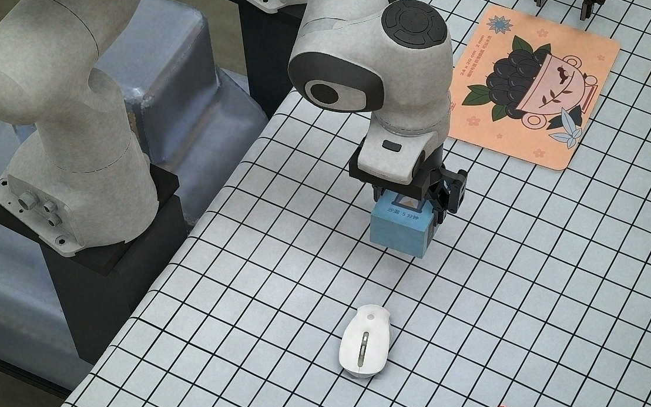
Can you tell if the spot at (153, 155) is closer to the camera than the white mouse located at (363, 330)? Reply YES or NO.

NO

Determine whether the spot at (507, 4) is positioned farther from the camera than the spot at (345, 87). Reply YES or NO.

YES

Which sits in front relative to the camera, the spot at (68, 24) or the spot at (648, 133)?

spot at (68, 24)

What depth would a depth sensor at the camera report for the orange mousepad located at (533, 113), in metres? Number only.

1.99

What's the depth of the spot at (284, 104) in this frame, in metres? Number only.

2.03

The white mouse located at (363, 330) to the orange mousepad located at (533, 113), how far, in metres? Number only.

0.44

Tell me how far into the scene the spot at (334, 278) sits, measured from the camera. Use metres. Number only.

1.84

